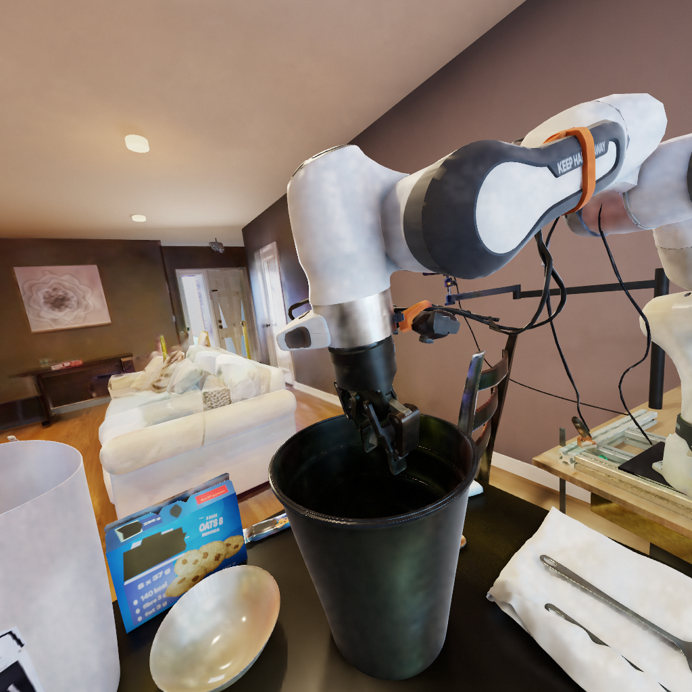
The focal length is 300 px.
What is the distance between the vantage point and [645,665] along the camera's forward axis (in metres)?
0.347

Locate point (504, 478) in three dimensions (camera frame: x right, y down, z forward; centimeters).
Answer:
(100.1, 83.5, 189.3)

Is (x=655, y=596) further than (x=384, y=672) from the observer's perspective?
Yes

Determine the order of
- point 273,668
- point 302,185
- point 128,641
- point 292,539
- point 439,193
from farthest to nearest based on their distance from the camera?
point 292,539 → point 128,641 → point 273,668 → point 302,185 → point 439,193

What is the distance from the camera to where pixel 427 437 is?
495mm

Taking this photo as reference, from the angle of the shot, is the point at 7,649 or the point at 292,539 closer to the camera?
the point at 7,649

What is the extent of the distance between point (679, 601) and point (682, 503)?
262 millimetres

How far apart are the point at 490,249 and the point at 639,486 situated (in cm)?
75.6

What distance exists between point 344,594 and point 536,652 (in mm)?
282

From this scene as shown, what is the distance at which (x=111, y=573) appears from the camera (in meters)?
0.451

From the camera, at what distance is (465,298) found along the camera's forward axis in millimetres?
1115

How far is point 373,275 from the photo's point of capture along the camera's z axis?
287mm

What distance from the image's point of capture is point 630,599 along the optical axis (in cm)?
42.4

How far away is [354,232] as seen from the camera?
0.866 ft

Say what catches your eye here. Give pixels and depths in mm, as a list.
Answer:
- black chair (472, 417): 834 mm
- black trash bin (350, 555): 303 mm
- bowl (219, 613): 465 mm
- blue box (144, 542): 474 mm

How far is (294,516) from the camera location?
0.330 metres

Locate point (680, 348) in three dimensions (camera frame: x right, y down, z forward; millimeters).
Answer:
(631, 4, 566)

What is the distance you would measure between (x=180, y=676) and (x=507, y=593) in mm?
447
